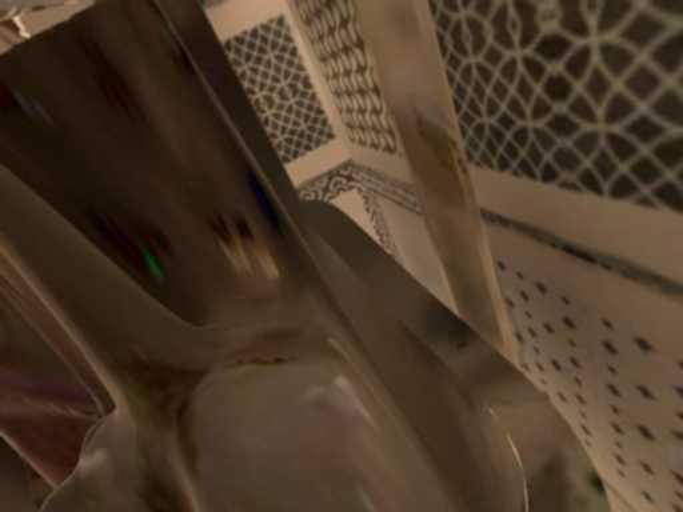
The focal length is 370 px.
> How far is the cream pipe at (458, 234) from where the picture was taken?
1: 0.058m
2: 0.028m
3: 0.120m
3
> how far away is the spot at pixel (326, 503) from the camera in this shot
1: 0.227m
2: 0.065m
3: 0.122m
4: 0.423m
2
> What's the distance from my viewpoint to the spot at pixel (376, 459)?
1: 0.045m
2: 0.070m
2
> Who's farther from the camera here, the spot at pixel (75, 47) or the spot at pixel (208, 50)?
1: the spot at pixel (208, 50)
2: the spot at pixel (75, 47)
1
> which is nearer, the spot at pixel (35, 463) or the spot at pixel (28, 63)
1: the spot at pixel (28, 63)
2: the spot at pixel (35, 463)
1
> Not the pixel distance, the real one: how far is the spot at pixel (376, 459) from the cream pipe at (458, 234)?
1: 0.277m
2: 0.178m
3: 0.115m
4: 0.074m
4
